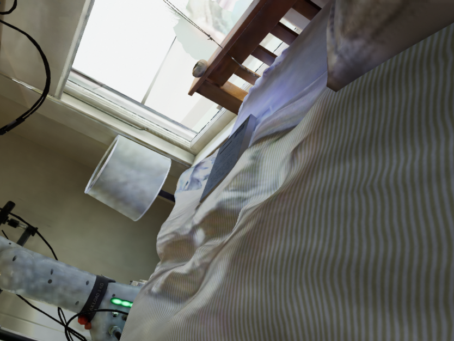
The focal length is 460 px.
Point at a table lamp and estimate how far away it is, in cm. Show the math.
Location: (120, 170)
Opposite edges: (120, 212), (154, 151)
Apparent size = √((154 - 120)² + (212 - 151)²) = 70 px
Real size ≈ 26.4 cm
Distance = focal length × real size / apparent size = 460 × 26.4 / 70 = 173.5 cm
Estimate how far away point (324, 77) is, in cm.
72.4
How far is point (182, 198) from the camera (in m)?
1.10
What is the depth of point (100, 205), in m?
2.13
